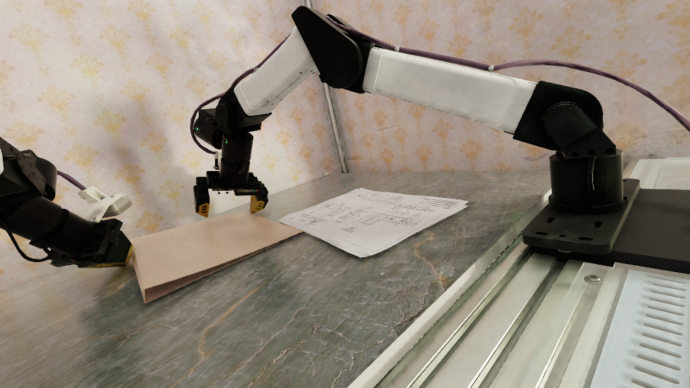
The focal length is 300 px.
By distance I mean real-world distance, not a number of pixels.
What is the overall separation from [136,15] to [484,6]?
0.80m

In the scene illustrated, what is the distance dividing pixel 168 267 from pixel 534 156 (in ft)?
2.41

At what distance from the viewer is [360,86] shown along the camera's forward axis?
397 millimetres

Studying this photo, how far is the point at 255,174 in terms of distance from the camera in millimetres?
913

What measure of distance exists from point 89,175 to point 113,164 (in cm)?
5.0

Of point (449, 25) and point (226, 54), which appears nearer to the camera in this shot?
point (449, 25)

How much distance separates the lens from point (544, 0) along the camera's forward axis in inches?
22.05

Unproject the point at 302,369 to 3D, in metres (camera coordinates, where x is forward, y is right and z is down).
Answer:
(0.223, -0.031, 0.131)

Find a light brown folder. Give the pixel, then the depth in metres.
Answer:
(169, 248), 0.523 metres

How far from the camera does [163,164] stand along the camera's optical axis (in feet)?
2.48

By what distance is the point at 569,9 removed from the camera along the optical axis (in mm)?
539

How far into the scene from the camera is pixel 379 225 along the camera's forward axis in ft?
1.53

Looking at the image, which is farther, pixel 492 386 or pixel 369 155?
pixel 369 155

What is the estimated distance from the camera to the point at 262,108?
522mm

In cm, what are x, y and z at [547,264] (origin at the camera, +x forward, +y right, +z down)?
(28.8, 19.6, 6.8)

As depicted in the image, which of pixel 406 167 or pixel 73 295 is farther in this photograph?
pixel 406 167

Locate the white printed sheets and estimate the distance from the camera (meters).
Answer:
(344, 217), 0.540 meters

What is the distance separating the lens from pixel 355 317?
0.27 m

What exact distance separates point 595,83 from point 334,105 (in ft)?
2.37
